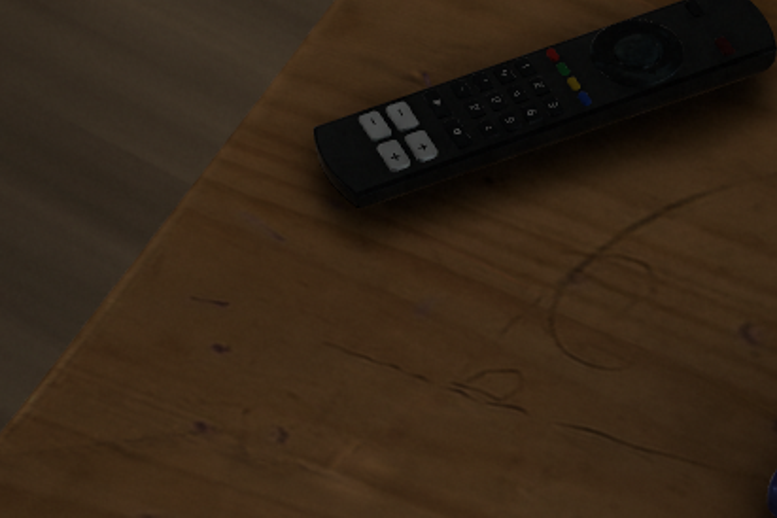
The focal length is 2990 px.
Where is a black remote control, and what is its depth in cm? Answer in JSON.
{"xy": [362, 163], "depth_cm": 97.8}
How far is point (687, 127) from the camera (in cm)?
101.0
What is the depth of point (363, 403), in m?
0.920
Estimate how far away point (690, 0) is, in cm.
102.8
